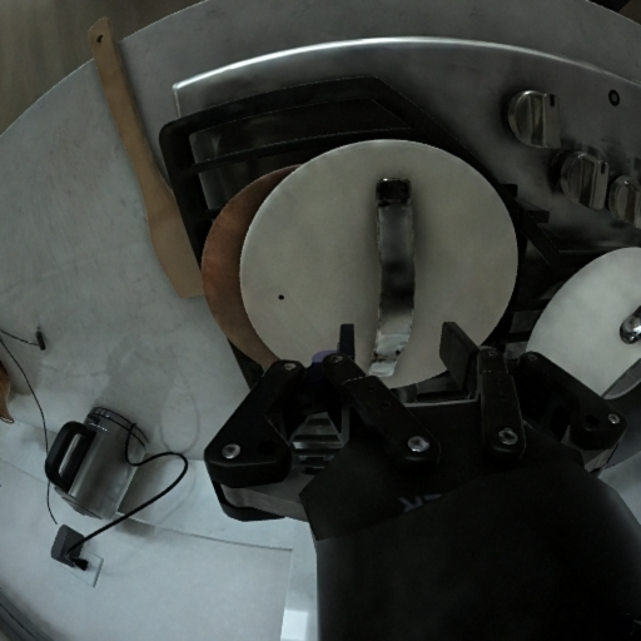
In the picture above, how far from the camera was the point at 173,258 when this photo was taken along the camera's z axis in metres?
0.28

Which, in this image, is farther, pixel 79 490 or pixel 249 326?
pixel 79 490

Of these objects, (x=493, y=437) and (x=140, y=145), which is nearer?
(x=493, y=437)

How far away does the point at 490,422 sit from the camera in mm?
75

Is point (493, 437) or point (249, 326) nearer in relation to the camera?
point (493, 437)

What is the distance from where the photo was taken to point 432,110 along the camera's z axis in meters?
0.18

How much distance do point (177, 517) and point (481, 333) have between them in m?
0.56

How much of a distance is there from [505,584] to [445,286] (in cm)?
20.0

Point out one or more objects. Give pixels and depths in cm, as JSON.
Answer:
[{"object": "wooden spatula", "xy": [105, 54], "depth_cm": 15.3}, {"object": "black stovetop grate", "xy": [241, 108], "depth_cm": 15.8}, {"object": "hob knob", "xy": [571, 180], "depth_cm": 16.9}, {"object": "steel electric kettle", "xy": [93, 480], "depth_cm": 38.0}]

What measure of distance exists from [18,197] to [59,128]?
0.407ft

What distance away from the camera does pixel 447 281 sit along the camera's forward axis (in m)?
0.20

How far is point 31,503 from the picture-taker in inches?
18.21

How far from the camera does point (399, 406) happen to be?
0.281 ft

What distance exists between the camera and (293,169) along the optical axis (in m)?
0.17

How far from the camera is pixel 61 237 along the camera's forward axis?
271 mm

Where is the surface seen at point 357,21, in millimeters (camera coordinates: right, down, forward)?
(26, -212, 151)

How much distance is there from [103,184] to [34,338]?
1.190 ft

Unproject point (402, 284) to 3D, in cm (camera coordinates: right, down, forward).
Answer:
(4.7, -2.0, 17.6)
